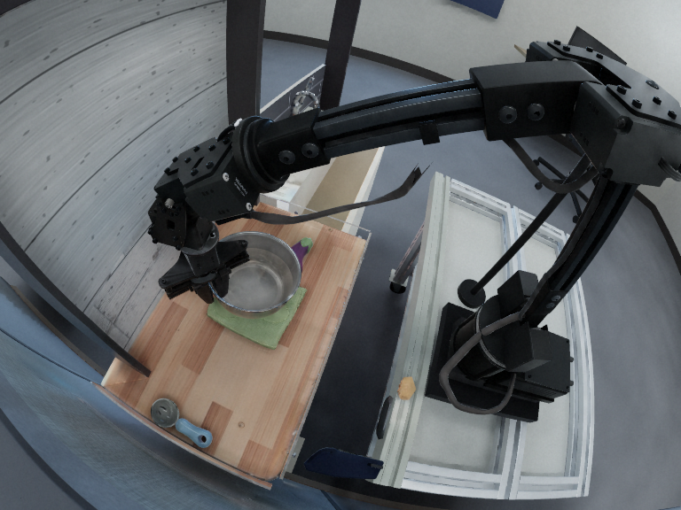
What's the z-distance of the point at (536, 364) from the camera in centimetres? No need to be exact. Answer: 26 cm
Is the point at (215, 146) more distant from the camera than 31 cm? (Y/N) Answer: N
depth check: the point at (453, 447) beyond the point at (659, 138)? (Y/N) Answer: Y
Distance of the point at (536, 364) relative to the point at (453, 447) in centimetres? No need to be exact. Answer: 21 cm
